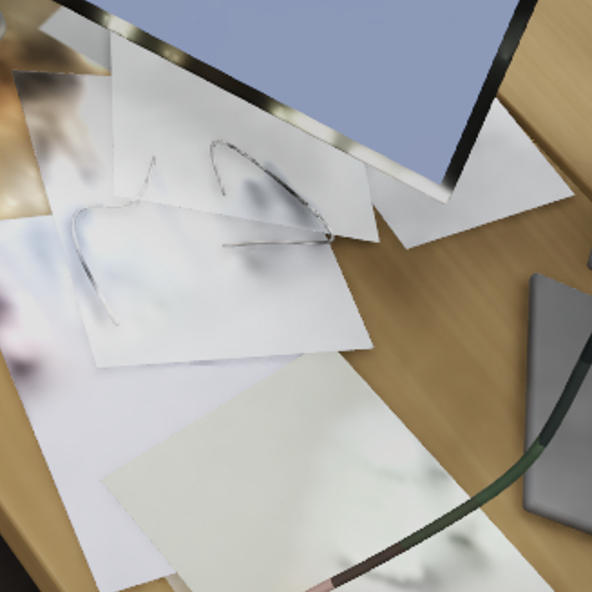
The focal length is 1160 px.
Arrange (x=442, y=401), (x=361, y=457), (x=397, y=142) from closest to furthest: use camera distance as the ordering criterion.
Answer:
1. (x=397, y=142)
2. (x=361, y=457)
3. (x=442, y=401)

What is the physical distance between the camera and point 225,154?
3.053 feet

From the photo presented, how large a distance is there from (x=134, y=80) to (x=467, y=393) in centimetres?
36.5

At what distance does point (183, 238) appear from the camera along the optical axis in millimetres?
859

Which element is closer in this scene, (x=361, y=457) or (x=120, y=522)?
(x=120, y=522)

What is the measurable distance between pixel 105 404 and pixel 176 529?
0.316 feet

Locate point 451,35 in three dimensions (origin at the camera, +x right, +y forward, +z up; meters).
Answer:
(0.085, 0.639, 0.142)

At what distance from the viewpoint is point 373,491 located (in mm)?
782

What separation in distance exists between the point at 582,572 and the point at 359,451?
0.184 m

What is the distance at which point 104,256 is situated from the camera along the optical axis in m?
0.819

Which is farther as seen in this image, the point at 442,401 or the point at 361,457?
the point at 442,401

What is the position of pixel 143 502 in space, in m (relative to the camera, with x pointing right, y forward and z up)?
(-0.094, 0.710, -0.127)

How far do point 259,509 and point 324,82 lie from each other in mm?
271

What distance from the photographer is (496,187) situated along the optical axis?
41.07 inches

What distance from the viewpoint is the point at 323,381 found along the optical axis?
825mm

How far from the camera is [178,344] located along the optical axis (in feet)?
2.604

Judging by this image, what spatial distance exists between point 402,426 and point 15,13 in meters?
0.454

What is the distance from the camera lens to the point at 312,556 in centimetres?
73.2

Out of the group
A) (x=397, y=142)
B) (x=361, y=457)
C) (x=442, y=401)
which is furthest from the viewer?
(x=442, y=401)

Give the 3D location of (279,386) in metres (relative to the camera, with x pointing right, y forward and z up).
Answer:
(-0.011, 0.806, -0.063)

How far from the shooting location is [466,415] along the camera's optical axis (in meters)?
0.865

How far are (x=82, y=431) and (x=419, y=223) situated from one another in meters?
0.374
